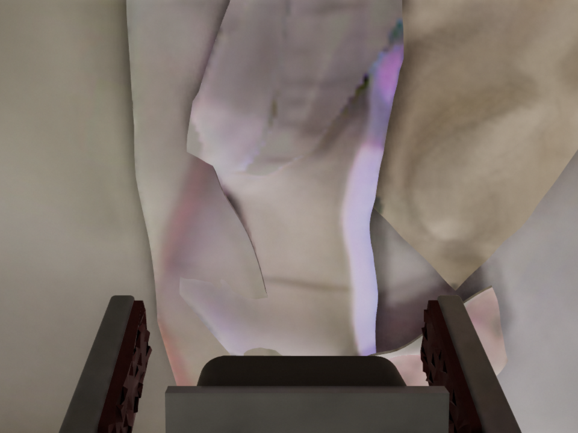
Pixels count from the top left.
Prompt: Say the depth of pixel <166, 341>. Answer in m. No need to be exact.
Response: Around 0.20 metres.

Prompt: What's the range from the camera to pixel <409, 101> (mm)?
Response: Around 161 millimetres.

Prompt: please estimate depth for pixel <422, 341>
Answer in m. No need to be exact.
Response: Around 0.17 metres.

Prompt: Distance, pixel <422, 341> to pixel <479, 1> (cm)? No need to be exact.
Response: Around 8 centimetres.

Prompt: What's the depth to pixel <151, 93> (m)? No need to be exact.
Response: Around 0.15 metres.

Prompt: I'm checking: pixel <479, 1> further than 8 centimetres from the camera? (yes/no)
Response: Yes.

